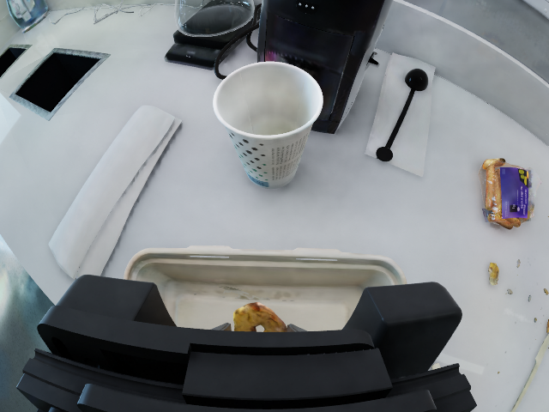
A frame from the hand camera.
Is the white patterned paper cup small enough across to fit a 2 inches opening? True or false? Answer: false
